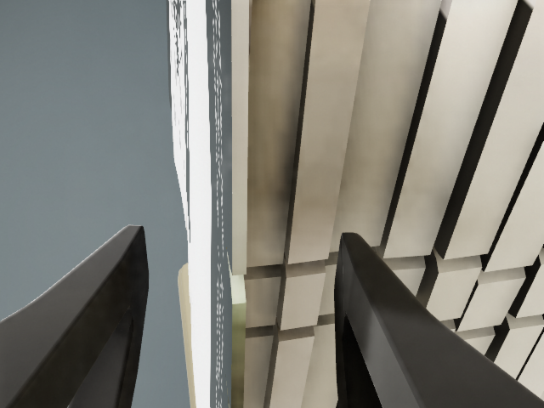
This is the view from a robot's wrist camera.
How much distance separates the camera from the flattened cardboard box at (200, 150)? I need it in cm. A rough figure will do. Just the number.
18

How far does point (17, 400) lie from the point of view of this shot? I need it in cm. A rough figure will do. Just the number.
6

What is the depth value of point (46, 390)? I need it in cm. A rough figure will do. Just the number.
7

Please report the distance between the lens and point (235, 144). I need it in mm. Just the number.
82

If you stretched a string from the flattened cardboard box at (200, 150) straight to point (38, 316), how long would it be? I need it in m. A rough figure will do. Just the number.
0.10

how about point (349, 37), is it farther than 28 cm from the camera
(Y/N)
N

